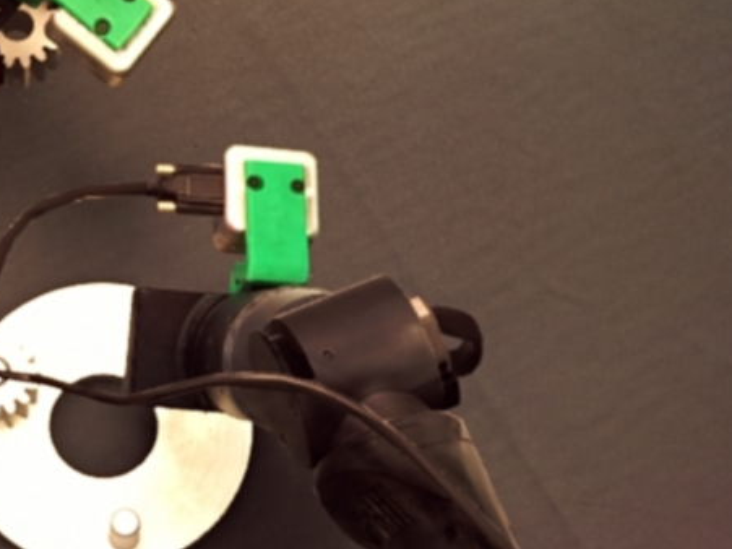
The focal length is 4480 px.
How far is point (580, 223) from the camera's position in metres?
2.119

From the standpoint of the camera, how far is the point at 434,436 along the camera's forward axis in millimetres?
1749

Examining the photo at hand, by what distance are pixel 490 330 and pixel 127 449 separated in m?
0.180

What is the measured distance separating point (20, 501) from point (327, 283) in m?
0.180

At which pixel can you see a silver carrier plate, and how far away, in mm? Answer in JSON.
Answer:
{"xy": [25, 483], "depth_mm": 2048}

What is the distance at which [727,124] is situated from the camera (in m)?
2.141

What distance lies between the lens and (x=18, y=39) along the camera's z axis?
2126mm

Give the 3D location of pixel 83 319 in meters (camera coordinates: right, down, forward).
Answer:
(-0.131, 0.021, 2.075)

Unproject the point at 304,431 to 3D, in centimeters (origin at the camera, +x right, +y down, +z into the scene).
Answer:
(-2.4, 6.1, 175.5)

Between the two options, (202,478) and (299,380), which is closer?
(299,380)

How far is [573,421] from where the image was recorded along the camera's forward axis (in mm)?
2087

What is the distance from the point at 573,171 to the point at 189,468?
237 millimetres

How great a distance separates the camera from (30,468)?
205.0 cm

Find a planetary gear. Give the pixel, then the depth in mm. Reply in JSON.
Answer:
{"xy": [13, 395], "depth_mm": 2034}

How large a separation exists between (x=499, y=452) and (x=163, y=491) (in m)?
0.158

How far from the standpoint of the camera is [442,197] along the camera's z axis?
2117mm

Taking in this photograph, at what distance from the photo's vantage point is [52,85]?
2.120 metres
